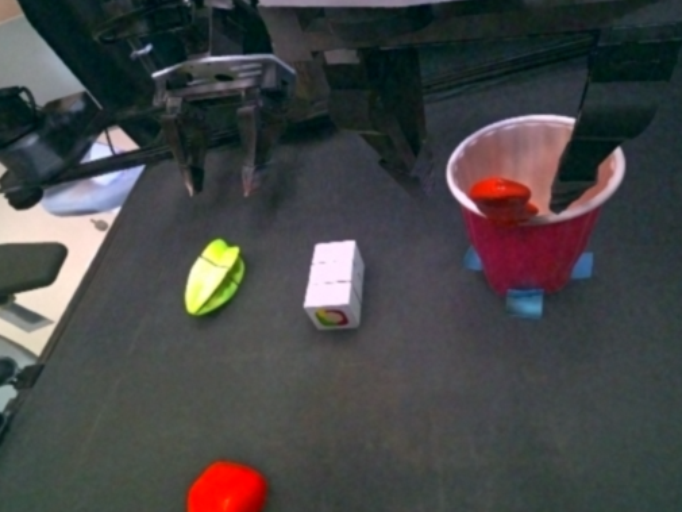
depth of the spot at column 203, row 416
(1) 55.1 centimetres
(2) 32.8 centimetres
Answer:
2
What is the distance between the camera and the spot at column 492, row 77?
(1) 85.2 centimetres
(2) 31.7 centimetres
(3) 51.9 centimetres
Answer:
3
How much is the distance from the spot at column 492, row 77 to the green toy star fruit at column 223, row 256?
(1) 21.3 centimetres
(2) 40.6 centimetres
Answer:
2
how much farther is the green toy star fruit at column 223, row 256 compared to the spot at column 181, row 403
(1) 12.3 centimetres
(2) 3.0 centimetres
(3) 6.0 centimetres
Answer:
3
distance from camera to the blue tape at column 515, row 299?
(1) 31.1 centimetres
(2) 18.6 centimetres
Answer:
1
How far back from the lens is the white sushi slice at column 346, row 308?
(1) 12.7 centimetres
(2) 20.1 centimetres
(3) 31.7 centimetres
Answer:
3
Identify whichever of the spot at column 319, row 381 and the spot at column 342, row 97 lies farther from the camera.
(1) the spot at column 342, row 97
(2) the spot at column 319, row 381
Answer:
2
Is the spot at column 597, row 122 further back in the scene than the spot at column 565, row 154?
(1) No
(2) Yes
Answer:
1
